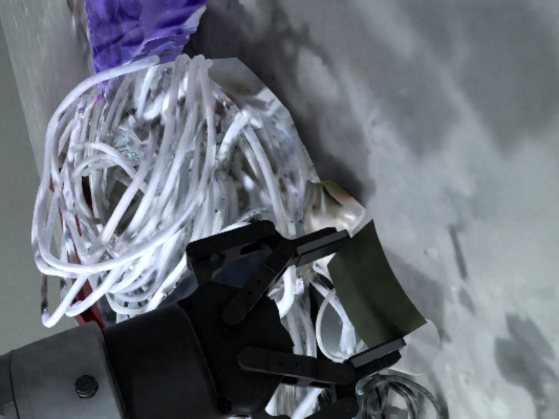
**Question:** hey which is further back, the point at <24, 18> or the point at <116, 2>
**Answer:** The point at <24, 18>

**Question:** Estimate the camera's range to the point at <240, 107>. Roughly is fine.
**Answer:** Approx. 0.66m

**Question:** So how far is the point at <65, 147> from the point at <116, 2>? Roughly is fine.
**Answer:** Approx. 1.20m

